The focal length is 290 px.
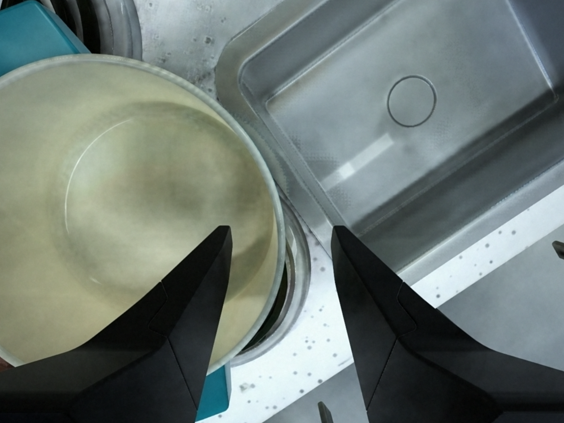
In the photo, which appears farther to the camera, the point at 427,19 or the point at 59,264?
the point at 427,19

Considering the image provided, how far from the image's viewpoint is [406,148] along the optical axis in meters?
0.241

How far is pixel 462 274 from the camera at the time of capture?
192mm

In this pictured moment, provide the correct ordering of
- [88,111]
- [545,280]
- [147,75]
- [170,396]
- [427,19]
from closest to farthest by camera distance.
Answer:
[170,396]
[147,75]
[88,111]
[427,19]
[545,280]

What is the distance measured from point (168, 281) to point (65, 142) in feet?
0.369

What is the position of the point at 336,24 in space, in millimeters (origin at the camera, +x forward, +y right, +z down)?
(192, 37, -125)

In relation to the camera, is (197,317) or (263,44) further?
(263,44)

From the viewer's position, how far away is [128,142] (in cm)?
14.9

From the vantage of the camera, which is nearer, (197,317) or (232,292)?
(197,317)

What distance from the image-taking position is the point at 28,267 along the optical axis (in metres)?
0.131

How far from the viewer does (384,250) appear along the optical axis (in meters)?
0.213

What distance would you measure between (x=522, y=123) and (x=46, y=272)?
0.348 m

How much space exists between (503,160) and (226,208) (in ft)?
0.682

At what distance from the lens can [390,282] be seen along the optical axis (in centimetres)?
7.5

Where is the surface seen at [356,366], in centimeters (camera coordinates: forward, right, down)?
(8.6, 2.2, 4.7)

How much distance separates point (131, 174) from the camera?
151mm

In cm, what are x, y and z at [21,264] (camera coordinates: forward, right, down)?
(12.8, -11.7, 2.4)

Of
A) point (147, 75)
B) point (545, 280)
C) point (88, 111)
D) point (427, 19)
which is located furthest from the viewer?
point (545, 280)

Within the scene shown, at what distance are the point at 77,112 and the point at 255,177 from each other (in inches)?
3.35

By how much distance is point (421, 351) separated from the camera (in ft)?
0.178

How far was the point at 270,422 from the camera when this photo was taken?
0.862 metres

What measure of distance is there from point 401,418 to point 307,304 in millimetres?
132

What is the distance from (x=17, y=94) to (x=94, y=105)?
3.2 cm
